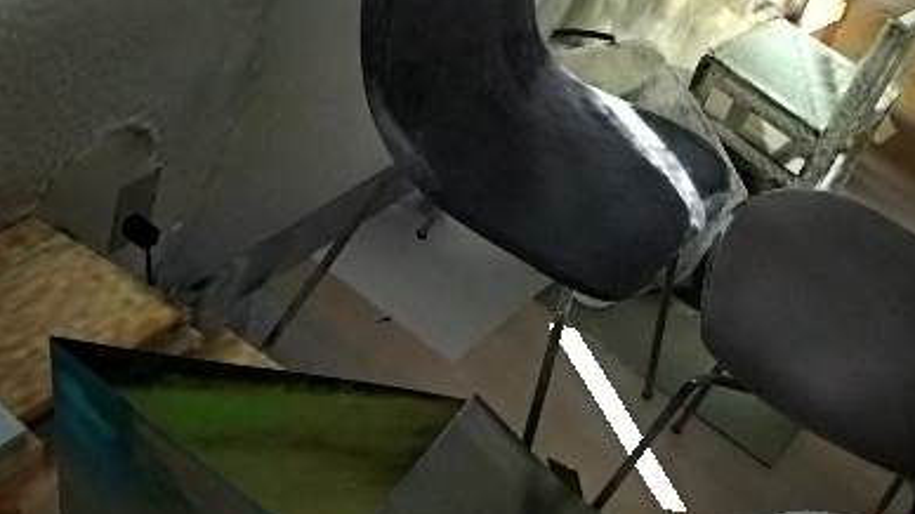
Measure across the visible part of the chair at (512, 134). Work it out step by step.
True size ≈ 53.6 cm
Opposite edges: (363, 82), (721, 207)
Size in the image = √((721 - 363)² + (207 - 82)²) = 379 px
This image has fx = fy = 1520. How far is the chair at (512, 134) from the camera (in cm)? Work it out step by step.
Distance = focal length × true size / size in the image = 1520 × 53.6 / 379 = 215.0 cm
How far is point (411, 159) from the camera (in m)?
1.970
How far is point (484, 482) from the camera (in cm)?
108.5
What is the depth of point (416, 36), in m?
2.000
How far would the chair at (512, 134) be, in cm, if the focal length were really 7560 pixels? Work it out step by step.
Distance = focal length × true size / size in the image = 7560 × 53.6 / 379 = 1069.2 cm
